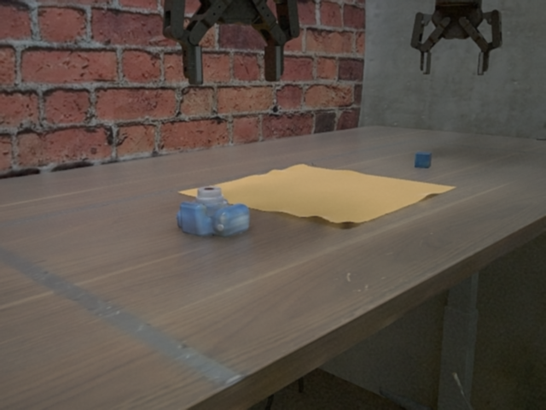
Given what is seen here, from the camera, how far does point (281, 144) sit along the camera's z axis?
4.463 ft

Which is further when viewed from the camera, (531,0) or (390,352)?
(390,352)

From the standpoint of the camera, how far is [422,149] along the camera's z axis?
128.7cm

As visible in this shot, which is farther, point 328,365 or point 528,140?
point 328,365

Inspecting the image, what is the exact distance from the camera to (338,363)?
6.582 ft

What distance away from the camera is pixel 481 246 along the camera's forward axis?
2.027ft

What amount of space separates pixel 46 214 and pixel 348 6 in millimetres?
1109

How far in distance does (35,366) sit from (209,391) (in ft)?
0.393

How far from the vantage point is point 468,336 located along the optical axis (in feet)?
5.257

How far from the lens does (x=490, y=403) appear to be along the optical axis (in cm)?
163.7

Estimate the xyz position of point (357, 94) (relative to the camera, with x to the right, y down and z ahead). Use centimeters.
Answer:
(24.2, -31.4, 166.2)

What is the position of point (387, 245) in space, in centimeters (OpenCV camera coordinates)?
(12.2, 4.3, 62.2)

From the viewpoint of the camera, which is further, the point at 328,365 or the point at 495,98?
the point at 328,365

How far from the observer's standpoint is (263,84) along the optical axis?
1.390 meters

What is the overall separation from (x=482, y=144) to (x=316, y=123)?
43.2 centimetres

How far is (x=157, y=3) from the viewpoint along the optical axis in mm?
1147

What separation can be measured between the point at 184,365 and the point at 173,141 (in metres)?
0.885
